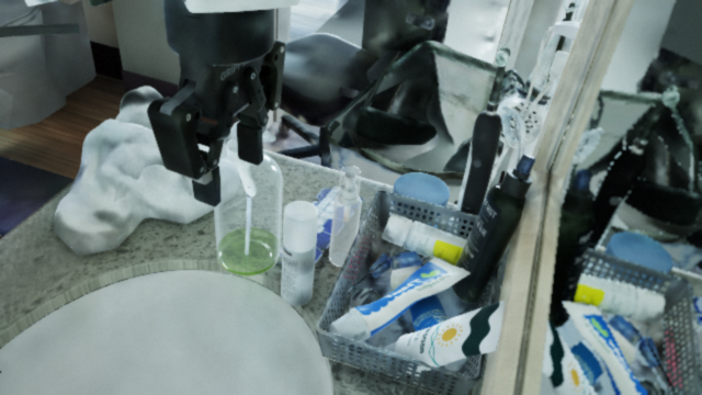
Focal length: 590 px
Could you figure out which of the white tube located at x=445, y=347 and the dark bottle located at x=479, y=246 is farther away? I'd go with the dark bottle.
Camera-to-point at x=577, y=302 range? The depth is 31.0 cm.
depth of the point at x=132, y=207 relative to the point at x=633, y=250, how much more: 46.2 cm more distance.
